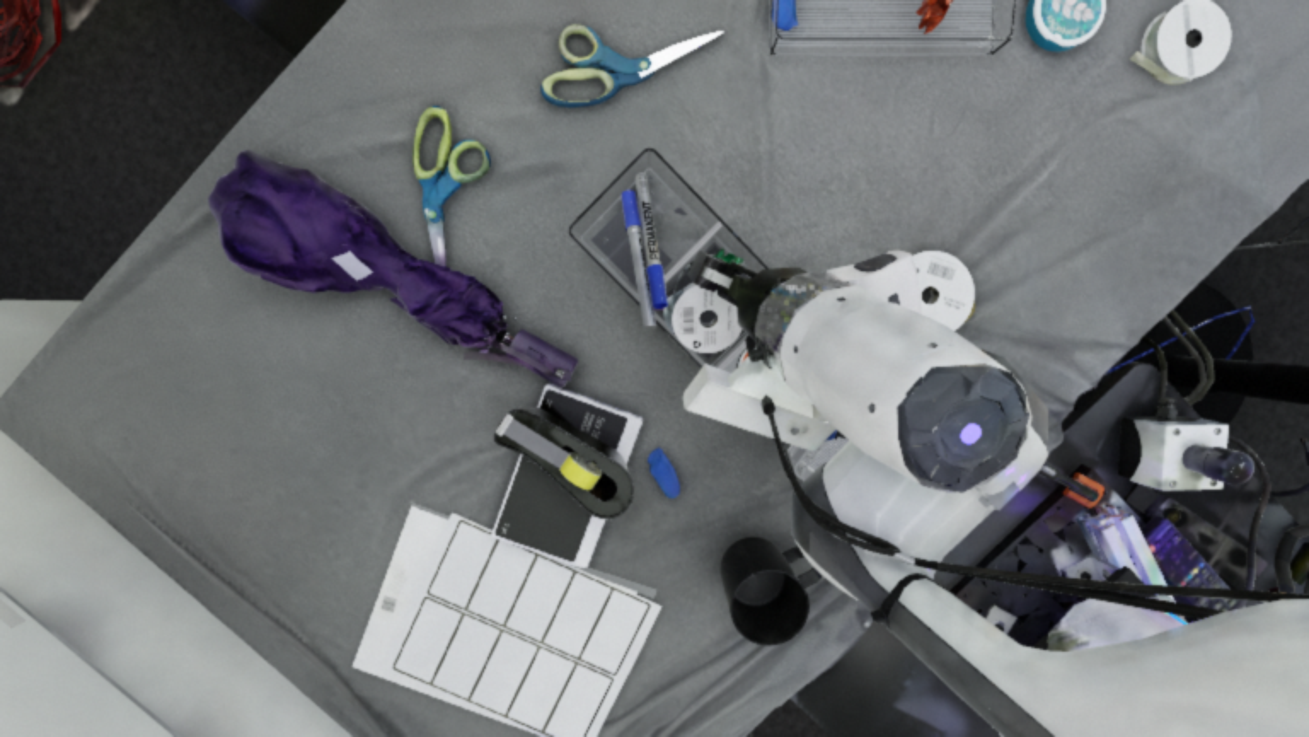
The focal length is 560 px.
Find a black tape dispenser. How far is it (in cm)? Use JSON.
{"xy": [554, 446], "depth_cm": 59.1}
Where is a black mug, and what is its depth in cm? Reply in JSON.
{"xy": [776, 597], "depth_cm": 64.9}
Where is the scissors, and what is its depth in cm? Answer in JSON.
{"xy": [624, 74], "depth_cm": 61.4}
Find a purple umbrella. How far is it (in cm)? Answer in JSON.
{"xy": [275, 207], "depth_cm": 55.6}
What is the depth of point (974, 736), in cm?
70.8
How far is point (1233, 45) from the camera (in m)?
0.631
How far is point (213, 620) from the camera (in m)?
0.672
